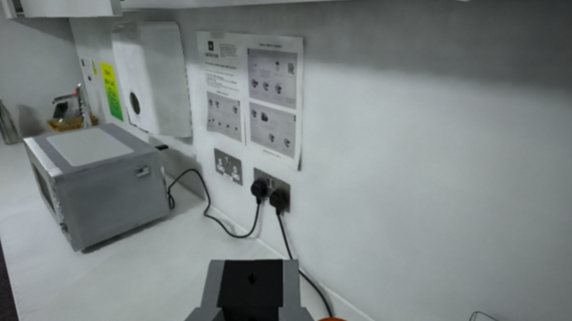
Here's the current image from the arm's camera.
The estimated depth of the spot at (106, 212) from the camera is 930 millimeters.
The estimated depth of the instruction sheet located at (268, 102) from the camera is 776 millimeters.
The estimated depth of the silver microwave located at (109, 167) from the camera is 900 millimeters.
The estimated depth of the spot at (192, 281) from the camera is 832 millimeters.
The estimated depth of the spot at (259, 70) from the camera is 766 millimeters.
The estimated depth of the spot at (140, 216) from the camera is 1011 millimeters.
